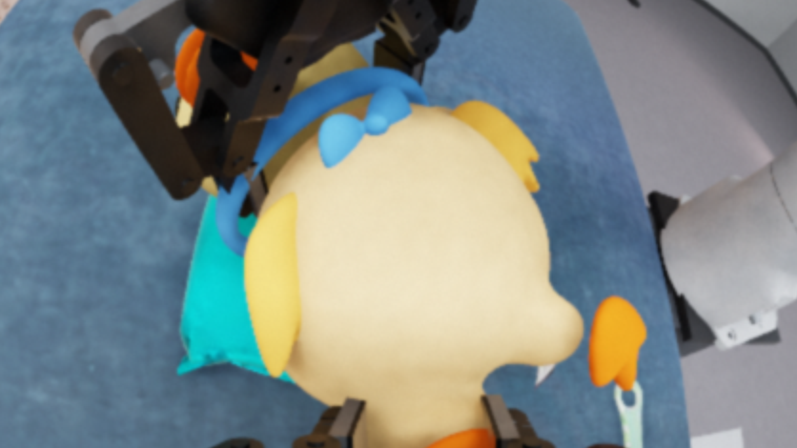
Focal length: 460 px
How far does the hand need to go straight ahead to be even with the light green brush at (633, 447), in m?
~0.168 m
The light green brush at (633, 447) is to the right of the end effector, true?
yes
